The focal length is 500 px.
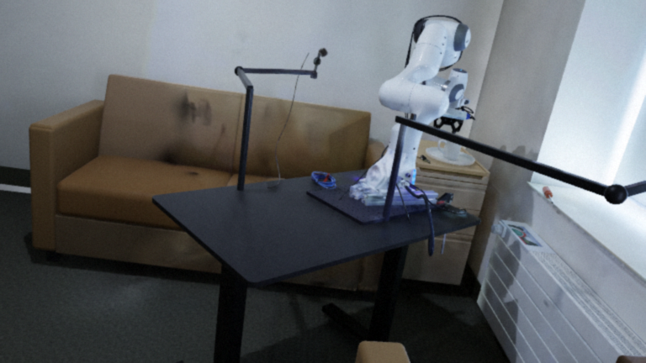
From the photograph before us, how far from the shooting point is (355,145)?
285.9cm

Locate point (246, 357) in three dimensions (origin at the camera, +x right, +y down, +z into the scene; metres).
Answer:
(-0.314, 0.727, 2.060)

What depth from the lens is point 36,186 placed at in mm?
2330

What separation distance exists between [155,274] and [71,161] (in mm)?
699

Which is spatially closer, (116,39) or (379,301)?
(379,301)

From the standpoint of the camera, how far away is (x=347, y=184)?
1969 millimetres

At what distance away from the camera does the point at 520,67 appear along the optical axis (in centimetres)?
257.9

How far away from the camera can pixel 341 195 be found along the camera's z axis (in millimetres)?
1837

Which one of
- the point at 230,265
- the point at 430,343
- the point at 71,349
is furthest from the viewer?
the point at 430,343

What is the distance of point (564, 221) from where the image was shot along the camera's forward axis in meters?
1.97

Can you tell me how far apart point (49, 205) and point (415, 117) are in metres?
1.79

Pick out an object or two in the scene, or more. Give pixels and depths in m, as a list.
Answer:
- white plate (438, 155): 2.673 m

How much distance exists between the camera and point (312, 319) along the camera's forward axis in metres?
2.37

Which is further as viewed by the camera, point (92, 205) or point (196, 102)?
point (196, 102)

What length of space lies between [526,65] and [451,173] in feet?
2.16

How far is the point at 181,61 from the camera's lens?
118.77 inches

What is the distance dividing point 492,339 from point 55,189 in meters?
2.21

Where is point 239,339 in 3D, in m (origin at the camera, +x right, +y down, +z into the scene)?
(-0.260, 0.492, 1.549)
